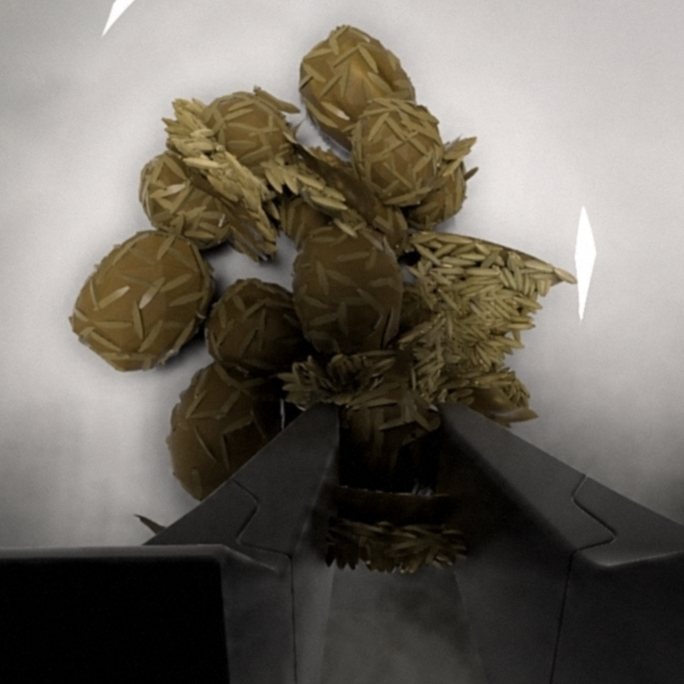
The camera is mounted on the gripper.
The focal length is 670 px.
1. When you look at this picture and think about how far things are from the camera, which would you say is nearer, point (502, 404) or point (108, 510)?
(A) point (108, 510) (B) point (502, 404)
(A)
2. When you look at this picture and think about how far things are from the camera, which would you say is nearer, point (149, 78) or point (643, 579)?
(A) point (149, 78) (B) point (643, 579)
(B)
3. What depth does the camera see point (112, 30) at?
(A) 5 inches (B) 3 inches (C) 1 inch (D) 2 inches
(A)
4. How far away does point (148, 114) sit from the point where this was shot?
(A) 5 inches (B) 3 inches
(A)
5. What distance separates point (112, 30) from point (108, 510)?
(A) 2 inches (B) 11 inches (C) 4 inches (D) 6 inches
(C)
6. What distance separates point (242, 403) from point (643, 579)? Roughly is fine.
3 inches
